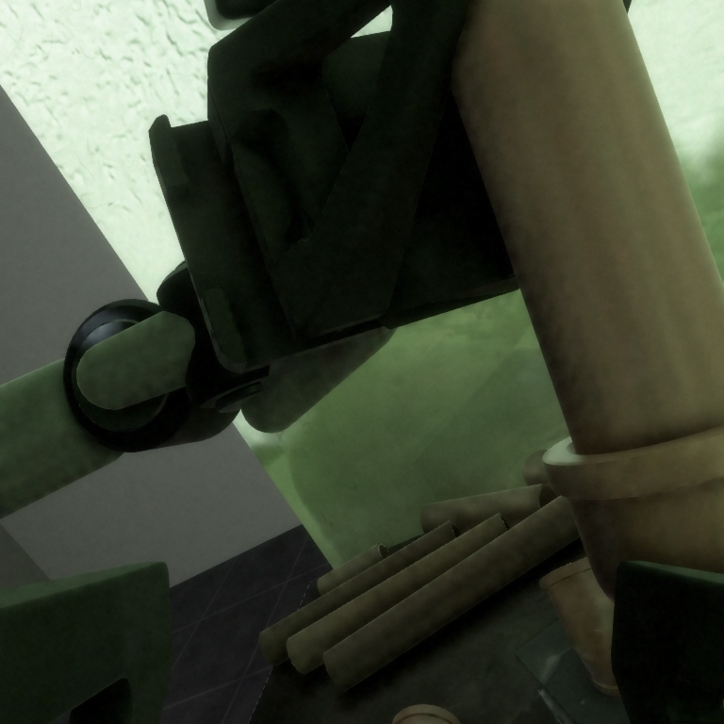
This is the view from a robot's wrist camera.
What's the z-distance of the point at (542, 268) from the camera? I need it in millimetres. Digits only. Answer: 94
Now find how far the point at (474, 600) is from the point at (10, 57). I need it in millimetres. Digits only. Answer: 487
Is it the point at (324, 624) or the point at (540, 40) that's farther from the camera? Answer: point at (324, 624)
